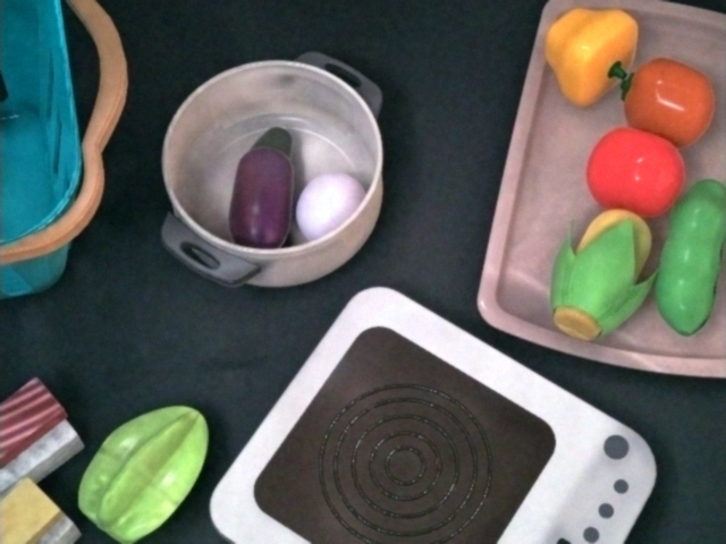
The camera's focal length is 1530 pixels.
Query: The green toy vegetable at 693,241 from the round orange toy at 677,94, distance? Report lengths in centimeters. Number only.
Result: 8.2
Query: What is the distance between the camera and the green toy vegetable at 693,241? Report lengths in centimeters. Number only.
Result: 78.2
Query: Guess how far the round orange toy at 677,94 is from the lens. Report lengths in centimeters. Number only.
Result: 80.5
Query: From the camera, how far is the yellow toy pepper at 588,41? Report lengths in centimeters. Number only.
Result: 81.3
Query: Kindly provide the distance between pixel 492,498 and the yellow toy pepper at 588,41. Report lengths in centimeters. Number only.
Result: 25.3
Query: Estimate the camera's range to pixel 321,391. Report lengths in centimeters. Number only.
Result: 75.2
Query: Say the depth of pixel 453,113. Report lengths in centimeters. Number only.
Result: 85.6
